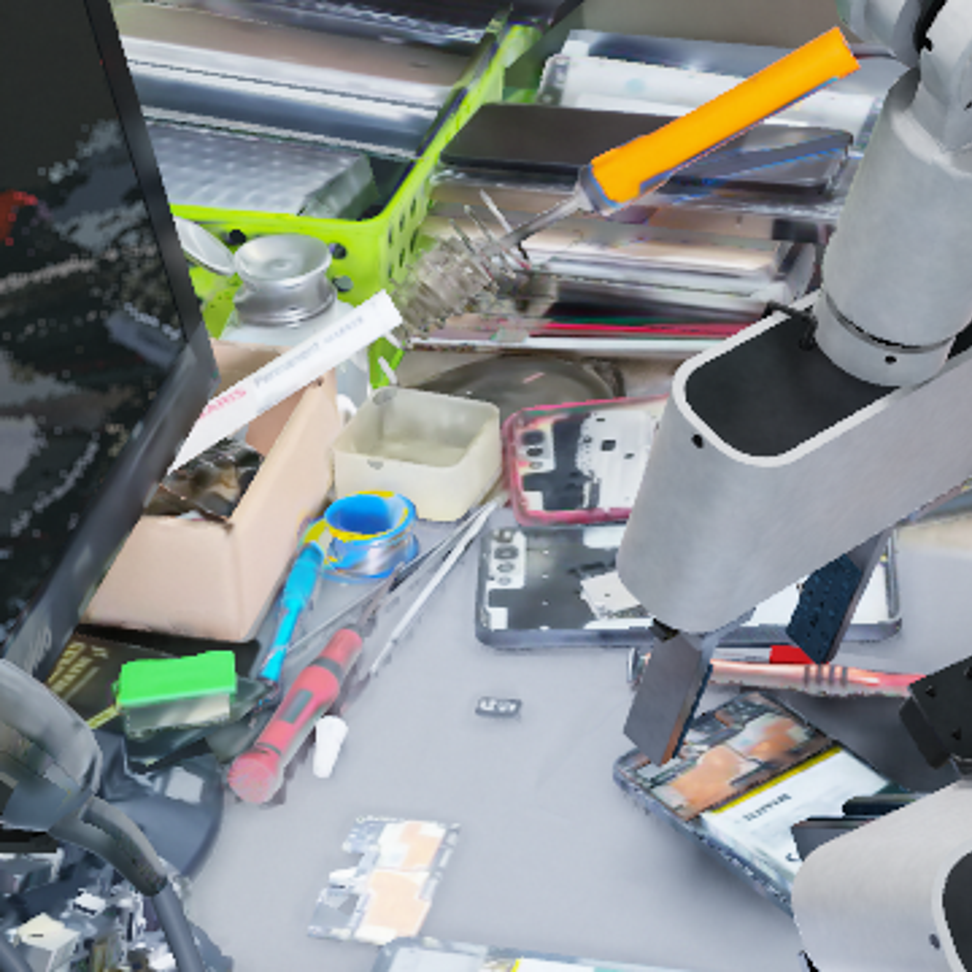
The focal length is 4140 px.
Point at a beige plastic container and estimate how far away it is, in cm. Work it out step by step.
Location: (379, 446)
Edges: (337, 437), (496, 469)
Size in pixels = sqrt((496 - 337)^2 + (469 - 437)^2) = 162 px
Real size ≈ 6.3 cm
Distance = focal length * real size / size in pixels = 4140 * 6.3 / 162 = 161.0 cm
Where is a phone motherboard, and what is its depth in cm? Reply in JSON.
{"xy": [403, 876], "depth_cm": 142.0}
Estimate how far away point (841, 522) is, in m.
1.354
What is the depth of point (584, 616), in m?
1.550
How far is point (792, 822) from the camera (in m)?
1.436
